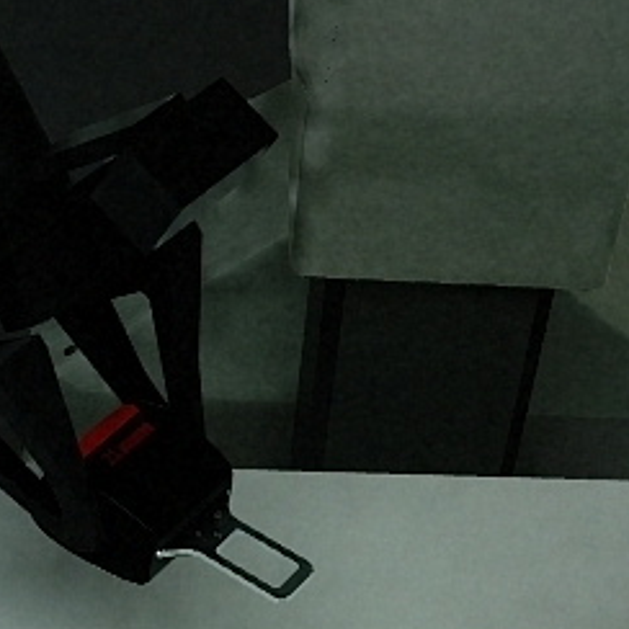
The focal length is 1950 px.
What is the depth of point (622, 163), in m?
0.954
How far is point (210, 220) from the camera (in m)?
1.319
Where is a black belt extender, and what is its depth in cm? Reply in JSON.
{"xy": [176, 483], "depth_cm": 59.6}
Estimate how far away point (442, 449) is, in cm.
112.3
